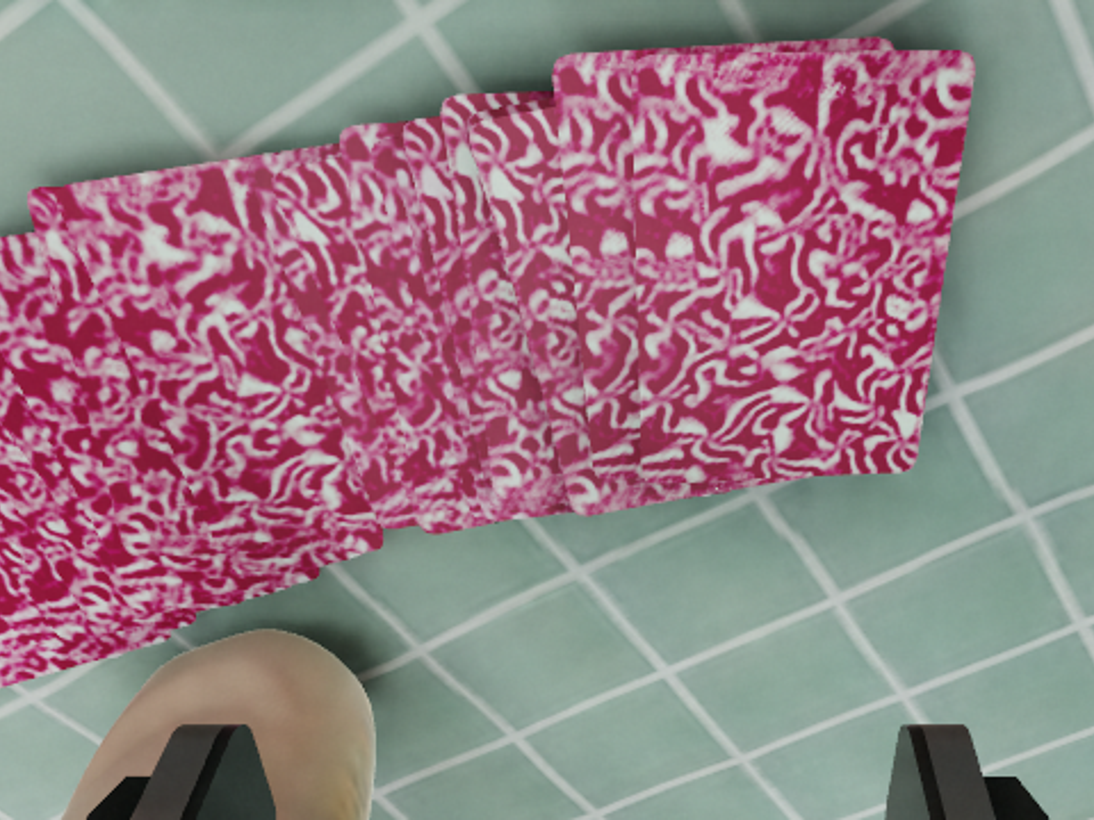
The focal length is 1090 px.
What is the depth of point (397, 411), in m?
0.227
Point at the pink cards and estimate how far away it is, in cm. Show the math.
Location: (181, 297)
Edge pixels: (84, 397), (311, 344)
Span in the image = sqrt((311 - 84)^2 + (397 - 344)^2) = 233 px
Actual span ≈ 4.9 cm
Depth = focal length * actual span / span in the image = 1090 * 4.9 / 233 = 22.9 cm
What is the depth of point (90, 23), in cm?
18.7
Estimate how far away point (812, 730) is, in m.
0.287
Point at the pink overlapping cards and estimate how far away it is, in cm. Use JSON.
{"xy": [418, 443], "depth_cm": 23.0}
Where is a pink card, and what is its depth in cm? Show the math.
Location: (803, 367)
Edge pixels: (636, 269), (945, 264)
Span in the image = sqrt((945 - 636)^2 + (269 - 264)^2) = 309 px
Actual span ≈ 5.7 cm
Depth = focal length * actual span / span in the image = 1090 * 5.7 / 309 = 20.1 cm
